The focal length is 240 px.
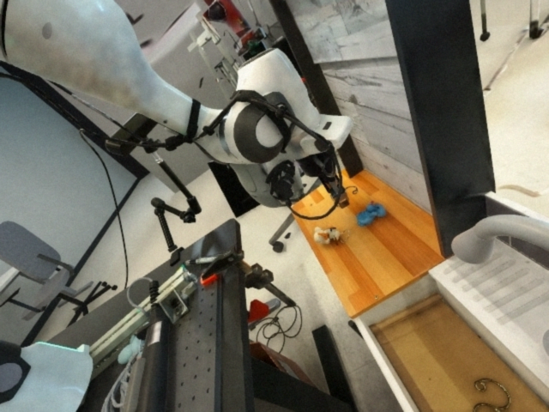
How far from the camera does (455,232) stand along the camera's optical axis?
1.249 feet

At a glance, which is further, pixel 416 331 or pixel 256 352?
pixel 256 352

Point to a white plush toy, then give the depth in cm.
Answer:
(328,234), 57.4 cm

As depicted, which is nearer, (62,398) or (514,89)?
(62,398)

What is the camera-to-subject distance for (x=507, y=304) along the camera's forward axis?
1.092 ft

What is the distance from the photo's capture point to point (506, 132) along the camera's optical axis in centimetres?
117.1

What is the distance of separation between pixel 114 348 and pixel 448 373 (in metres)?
0.616

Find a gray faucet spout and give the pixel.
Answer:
(520,227)

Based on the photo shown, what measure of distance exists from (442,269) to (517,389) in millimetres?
181

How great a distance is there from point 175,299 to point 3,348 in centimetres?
23.5

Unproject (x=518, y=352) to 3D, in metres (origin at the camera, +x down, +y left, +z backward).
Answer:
(0.185, -0.309, -0.299)

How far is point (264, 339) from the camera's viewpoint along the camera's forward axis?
1165 mm

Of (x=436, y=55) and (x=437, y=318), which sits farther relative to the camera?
(x=437, y=318)

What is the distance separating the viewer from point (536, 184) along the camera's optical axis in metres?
0.946

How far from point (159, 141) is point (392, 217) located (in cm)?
53.5

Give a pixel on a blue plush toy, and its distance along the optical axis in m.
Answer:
[364,221], 0.539 m

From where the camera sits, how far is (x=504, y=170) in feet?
3.453

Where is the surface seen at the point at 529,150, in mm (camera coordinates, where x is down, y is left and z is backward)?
(-246, -1134, -1048)

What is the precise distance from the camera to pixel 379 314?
0.461 metres

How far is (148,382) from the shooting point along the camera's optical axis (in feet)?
1.098
